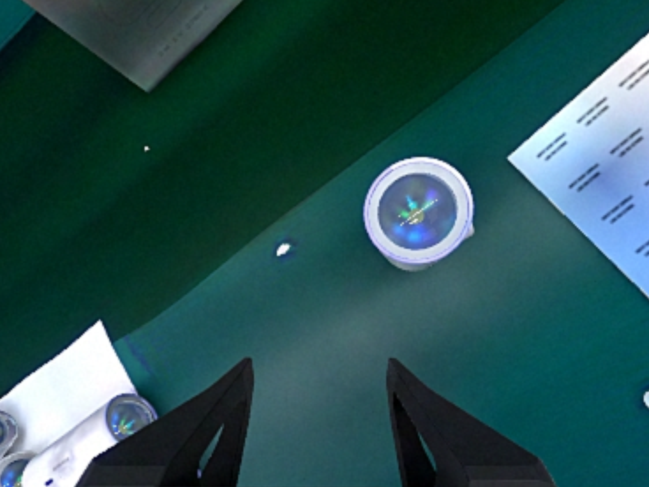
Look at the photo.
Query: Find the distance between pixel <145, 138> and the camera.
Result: around 32 centimeters
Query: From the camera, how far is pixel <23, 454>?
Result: around 29 centimeters
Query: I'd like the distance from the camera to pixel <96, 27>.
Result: around 26 centimeters
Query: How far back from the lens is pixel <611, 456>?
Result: around 21 centimeters
